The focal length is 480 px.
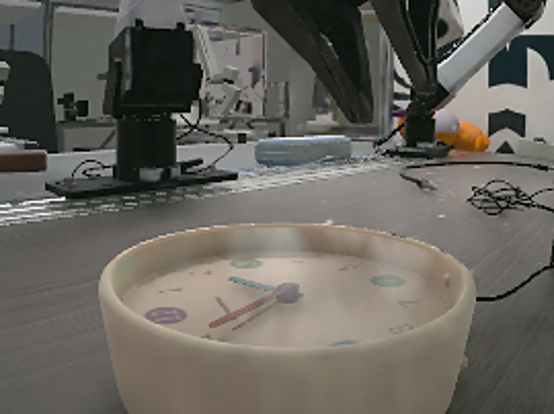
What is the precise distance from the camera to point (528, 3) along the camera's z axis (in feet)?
2.337

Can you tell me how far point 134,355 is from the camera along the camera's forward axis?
11.0cm

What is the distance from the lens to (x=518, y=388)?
0.463 ft

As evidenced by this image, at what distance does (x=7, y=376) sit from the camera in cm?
14.2

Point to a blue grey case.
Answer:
(271, 148)

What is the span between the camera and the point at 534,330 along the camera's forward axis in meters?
0.181

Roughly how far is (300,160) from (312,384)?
0.642 m

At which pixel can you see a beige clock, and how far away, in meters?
(317, 367), 0.095 meters

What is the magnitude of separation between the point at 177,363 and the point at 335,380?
0.034 metres

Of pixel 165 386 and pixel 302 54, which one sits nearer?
pixel 165 386

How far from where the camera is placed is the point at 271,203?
0.456m

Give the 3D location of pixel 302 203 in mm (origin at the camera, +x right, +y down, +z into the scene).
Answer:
(24, -3, 459)

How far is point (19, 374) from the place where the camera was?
145 millimetres

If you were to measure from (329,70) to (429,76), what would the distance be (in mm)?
47

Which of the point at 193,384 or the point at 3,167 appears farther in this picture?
the point at 3,167

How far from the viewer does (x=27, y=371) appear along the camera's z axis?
0.147 meters

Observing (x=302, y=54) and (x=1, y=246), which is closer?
(x=302, y=54)

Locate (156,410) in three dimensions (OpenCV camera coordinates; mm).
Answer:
(-29, 51, 110)

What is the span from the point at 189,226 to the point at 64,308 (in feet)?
0.544
